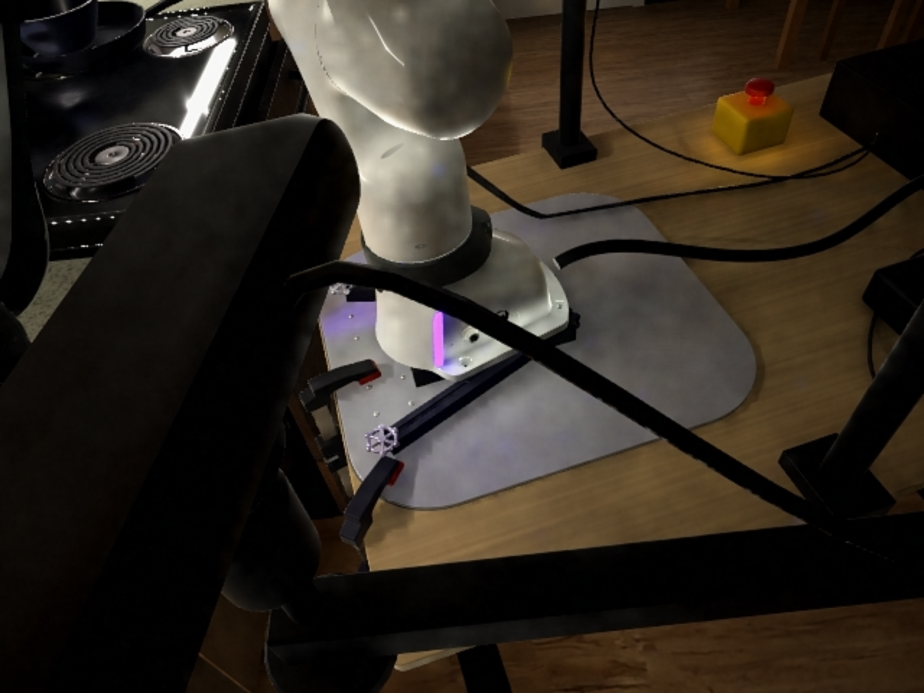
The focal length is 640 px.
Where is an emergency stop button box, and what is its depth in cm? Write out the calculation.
Position in the image: (748, 111)
Opposite edges: (736, 92), (768, 146)
Apparent size = sqrt((768 - 736)**2 + (146 - 92)**2) = 63 px
Real size ~ 9.5 cm
Depth = focal length * real size / apparent size = 640 * 9.5 / 63 = 96.5 cm
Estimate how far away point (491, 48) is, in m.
0.421
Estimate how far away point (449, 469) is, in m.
0.655
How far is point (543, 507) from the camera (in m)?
0.624
